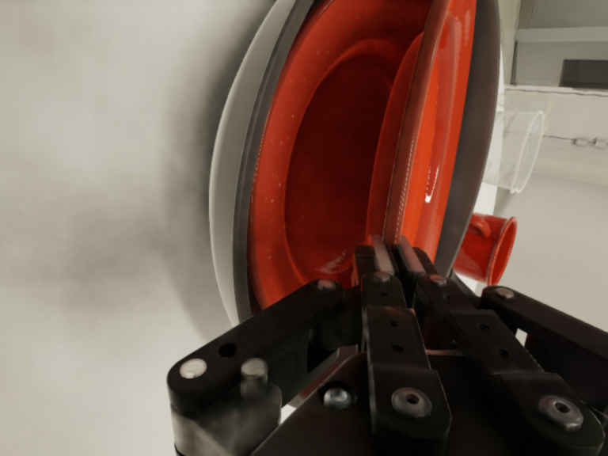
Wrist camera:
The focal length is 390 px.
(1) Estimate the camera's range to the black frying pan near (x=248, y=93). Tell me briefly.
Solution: It's about 144 millimeters away.
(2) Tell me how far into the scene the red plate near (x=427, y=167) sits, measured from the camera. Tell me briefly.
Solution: The depth is 341 millimeters.
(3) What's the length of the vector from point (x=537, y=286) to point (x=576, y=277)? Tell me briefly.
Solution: They're about 116 millimeters apart.
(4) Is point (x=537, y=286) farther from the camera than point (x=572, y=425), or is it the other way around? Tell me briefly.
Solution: That's point (x=537, y=286).
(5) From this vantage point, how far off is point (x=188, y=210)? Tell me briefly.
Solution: About 196 millimeters from the camera.
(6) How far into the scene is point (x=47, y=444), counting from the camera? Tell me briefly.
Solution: Looks like 173 millimeters.
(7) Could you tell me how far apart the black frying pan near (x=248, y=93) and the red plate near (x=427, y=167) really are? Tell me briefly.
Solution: Estimated: 236 millimeters.
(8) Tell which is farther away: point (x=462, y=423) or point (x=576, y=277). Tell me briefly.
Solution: I'd go with point (x=576, y=277).
